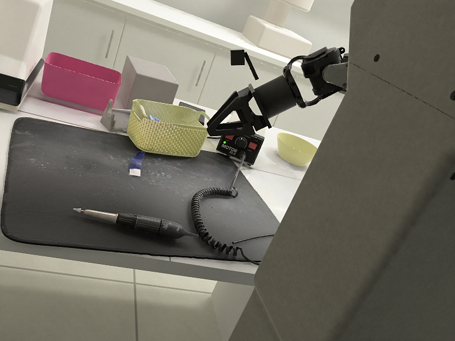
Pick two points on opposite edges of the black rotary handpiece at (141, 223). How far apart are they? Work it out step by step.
Physical size ≈ 17.8 cm
Edges: (84, 212), (198, 235)
Apparent size = √((198 - 84)² + (235 - 212)²) = 116 px
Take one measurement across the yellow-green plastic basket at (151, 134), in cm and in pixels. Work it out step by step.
Physical size ≈ 17.7 cm
Edges: (128, 123), (207, 136)
Apparent size = √((207 - 128)² + (136 - 123)²) = 80 px
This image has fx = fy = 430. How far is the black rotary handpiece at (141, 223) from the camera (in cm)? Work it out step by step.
Distance = focal length × physical size / apparent size = 430 × 17.8 / 116 = 66.0 cm
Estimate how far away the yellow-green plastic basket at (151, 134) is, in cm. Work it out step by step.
Distance = focal length × physical size / apparent size = 430 × 17.7 / 80 = 95.1 cm
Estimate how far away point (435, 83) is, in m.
0.35
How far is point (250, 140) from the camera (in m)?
1.06
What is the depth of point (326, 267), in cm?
42.9
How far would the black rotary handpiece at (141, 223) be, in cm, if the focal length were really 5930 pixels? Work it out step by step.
Distance = focal length × physical size / apparent size = 5930 × 17.8 / 116 = 909.9 cm
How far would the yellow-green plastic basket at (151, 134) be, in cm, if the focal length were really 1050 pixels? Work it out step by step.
Distance = focal length × physical size / apparent size = 1050 × 17.7 / 80 = 232.3 cm
